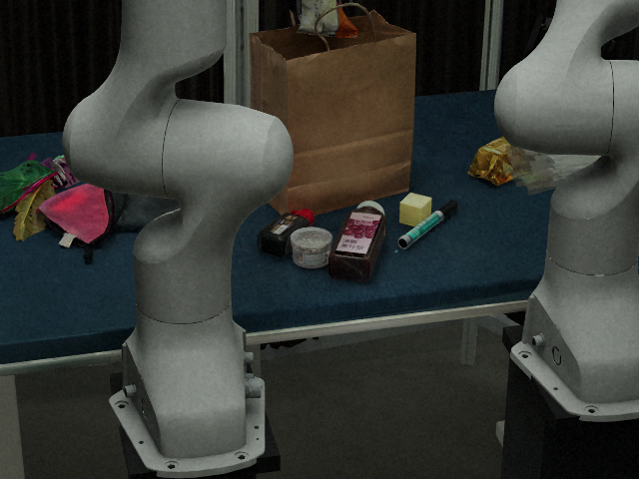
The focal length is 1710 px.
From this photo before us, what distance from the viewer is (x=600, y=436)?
211.8cm

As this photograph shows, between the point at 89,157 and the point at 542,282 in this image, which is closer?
the point at 89,157

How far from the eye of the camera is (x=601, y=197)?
197.6cm

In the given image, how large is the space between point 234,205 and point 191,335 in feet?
0.59

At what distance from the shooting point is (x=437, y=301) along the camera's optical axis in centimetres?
229.1

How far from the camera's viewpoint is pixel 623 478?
2.16 m

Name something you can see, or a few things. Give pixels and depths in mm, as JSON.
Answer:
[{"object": "black bottle", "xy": [271, 239], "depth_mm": 2337}, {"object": "dark bottle", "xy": [367, 228], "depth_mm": 2343}, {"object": "small round tub", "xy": [315, 258], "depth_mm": 2314}, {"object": "yellow cube", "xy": [421, 207], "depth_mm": 2408}]

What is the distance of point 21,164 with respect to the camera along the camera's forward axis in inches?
97.23

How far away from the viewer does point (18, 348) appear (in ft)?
7.13

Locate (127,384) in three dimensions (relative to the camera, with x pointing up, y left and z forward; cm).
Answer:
(-17.2, 22.8, 201.9)

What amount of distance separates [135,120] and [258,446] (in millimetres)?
405

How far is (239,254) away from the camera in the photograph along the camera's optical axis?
92.82 inches

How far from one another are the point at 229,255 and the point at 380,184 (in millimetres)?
611

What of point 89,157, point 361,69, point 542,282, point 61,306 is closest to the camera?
point 89,157

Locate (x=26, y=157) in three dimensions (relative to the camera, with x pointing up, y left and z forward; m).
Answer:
(0.126, 0.449, 2.610)

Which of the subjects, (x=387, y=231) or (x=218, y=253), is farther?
(x=387, y=231)

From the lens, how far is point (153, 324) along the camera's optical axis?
6.331 ft

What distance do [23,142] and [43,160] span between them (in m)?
0.07
